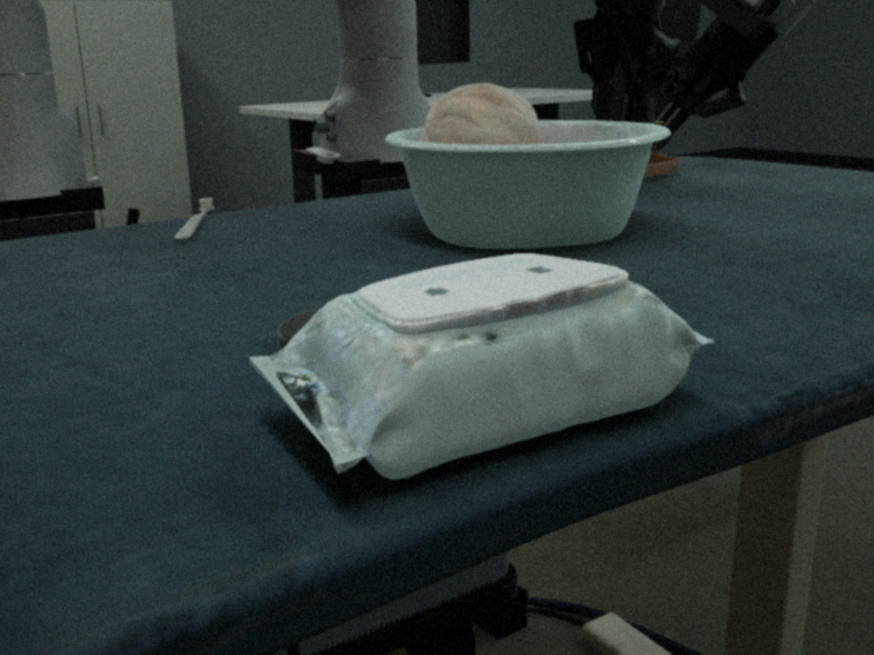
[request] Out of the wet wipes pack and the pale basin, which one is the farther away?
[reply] pale basin
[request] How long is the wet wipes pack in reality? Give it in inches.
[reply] 6.8
